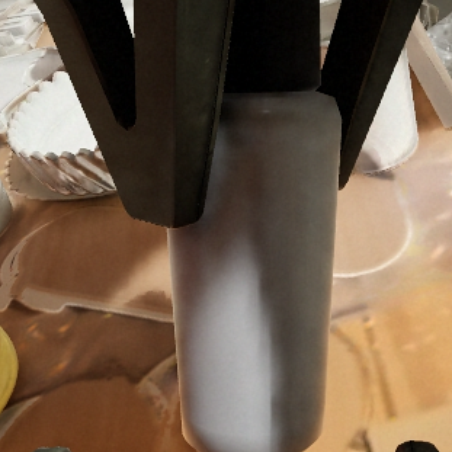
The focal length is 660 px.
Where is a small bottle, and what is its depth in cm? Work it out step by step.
Pixel: (246, 243)
Endpoints: (170, 273), (332, 283)
Span in the image = √((332 - 170)² + (283 - 273)²) = 162 px
Real span ≈ 2.6 cm
Depth = focal length · real span / span in the image = 660 · 2.6 / 162 = 10.6 cm
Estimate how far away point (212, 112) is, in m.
0.090
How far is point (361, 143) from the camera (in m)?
0.116
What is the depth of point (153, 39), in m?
0.083
